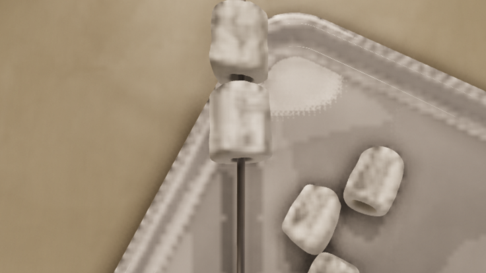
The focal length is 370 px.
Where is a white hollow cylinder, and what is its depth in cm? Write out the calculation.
Location: (241, 103)
Opposite edges: (241, 80), (241, 157)
Apparent size = 157 − 80 = 77 px
True size ≈ 2.3 cm
Depth = focal length × true size / apparent size = 370 × 2.3 / 77 = 11.1 cm
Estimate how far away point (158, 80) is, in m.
0.189
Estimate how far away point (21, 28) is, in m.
0.195
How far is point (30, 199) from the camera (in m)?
0.181
